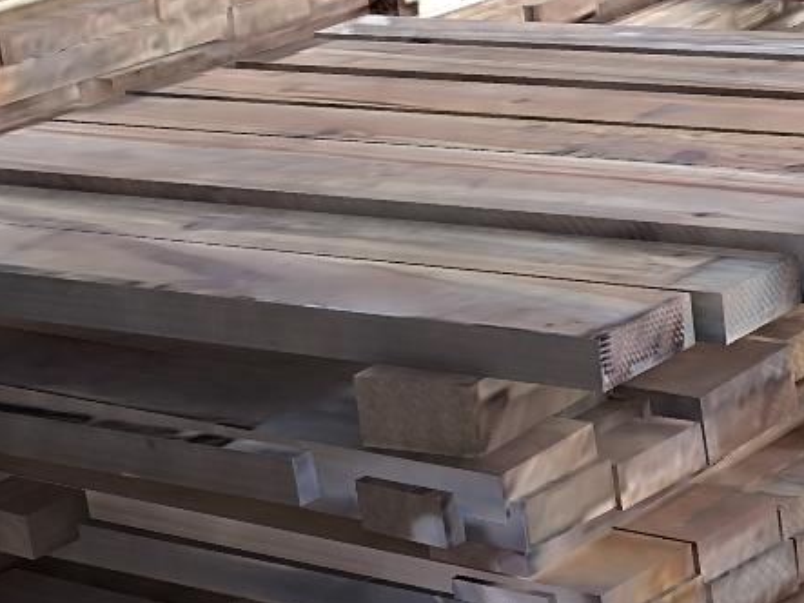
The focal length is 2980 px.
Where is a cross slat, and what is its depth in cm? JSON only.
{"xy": [432, 425], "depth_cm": 110.9}
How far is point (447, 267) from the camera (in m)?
1.177
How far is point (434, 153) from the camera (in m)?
1.363
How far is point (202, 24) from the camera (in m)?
1.643
